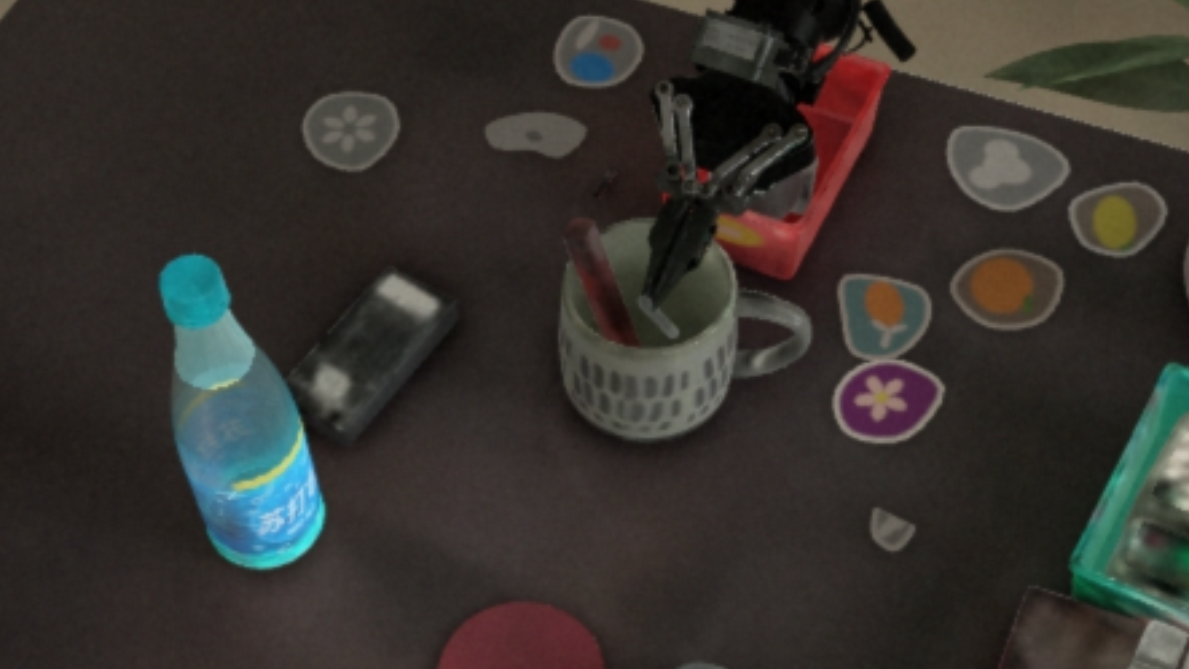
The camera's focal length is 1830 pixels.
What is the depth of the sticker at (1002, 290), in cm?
106.2
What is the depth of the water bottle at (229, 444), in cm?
95.9
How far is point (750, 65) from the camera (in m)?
0.92
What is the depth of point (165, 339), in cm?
114.1
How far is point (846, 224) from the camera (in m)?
1.13
